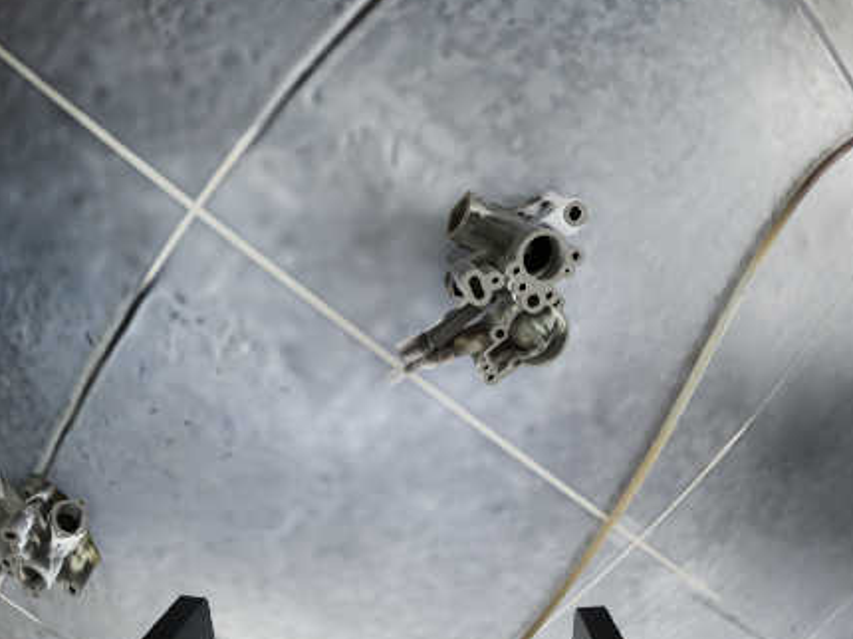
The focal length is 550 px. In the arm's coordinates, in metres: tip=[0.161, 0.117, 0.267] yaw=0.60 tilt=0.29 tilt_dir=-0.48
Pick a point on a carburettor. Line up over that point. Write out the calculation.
Carburettor: pixel (522, 332)
Going straight down, the gripper lands at: (369, 341)
Gap right in the image ≈ 0.090 m
Gap up in the image ≈ 0.010 m
Image right, in the arm's axes = (cos(yaw), sin(yaw)) = (cos(0.60), sin(0.60)) = (0.825, 0.565)
Image up, in the arm's axes = (-sin(yaw), cos(yaw)) = (-0.565, 0.825)
Move = gap right × image right + gap up × image up = 0.090 × (0.825, 0.565) + 0.010 × (-0.565, 0.825) = (0.069, 0.059) m
Goal = tip + move = (0.161, 0.117) + (0.069, 0.059) = (0.230, 0.176) m
Length of the move = √(0.069² + 0.059²) = 0.091 m
Lined up before the move (within 0.02 m)? 0.091 ≥ 0.02, so no
